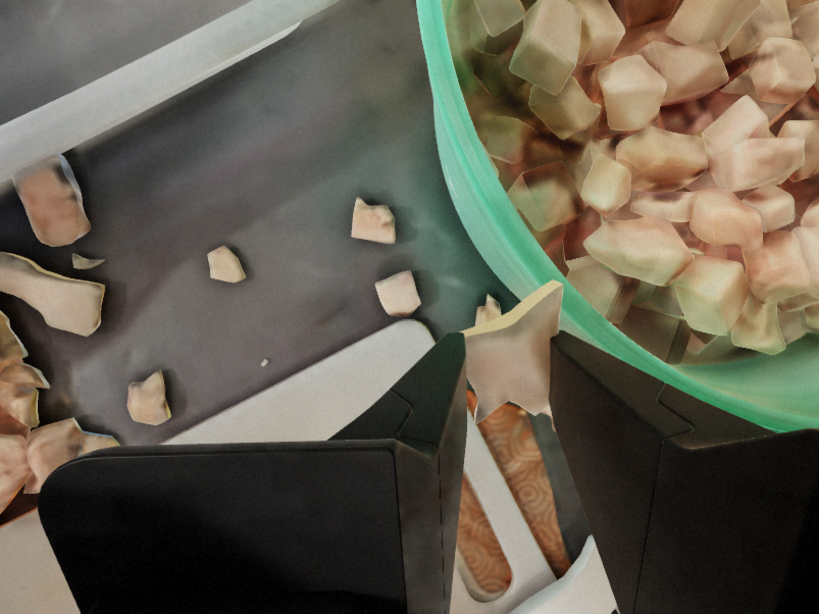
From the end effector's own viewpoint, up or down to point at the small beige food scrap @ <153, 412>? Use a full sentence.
Aiming the end effector at the small beige food scrap @ <153, 412> requires, in the camera image, a move down.
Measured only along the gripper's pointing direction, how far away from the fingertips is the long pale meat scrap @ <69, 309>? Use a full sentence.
The forward distance from the fingertips along the gripper's pointing direction to the long pale meat scrap @ <69, 309> is 5.0 in.
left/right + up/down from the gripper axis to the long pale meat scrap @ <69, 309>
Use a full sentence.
Aligning the claw with the long pale meat scrap @ <69, 309> in gripper coordinates takes 8.0 in left and 1.8 in down.
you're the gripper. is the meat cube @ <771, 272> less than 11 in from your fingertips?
Yes.
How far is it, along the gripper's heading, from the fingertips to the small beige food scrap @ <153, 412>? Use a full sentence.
Only counting the approach direction, the small beige food scrap @ <153, 412> is forward of the fingertip plane by 4.5 in.
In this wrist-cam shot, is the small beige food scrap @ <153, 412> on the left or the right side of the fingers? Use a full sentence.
To grasp the small beige food scrap @ <153, 412>, the jaws have to slide left.
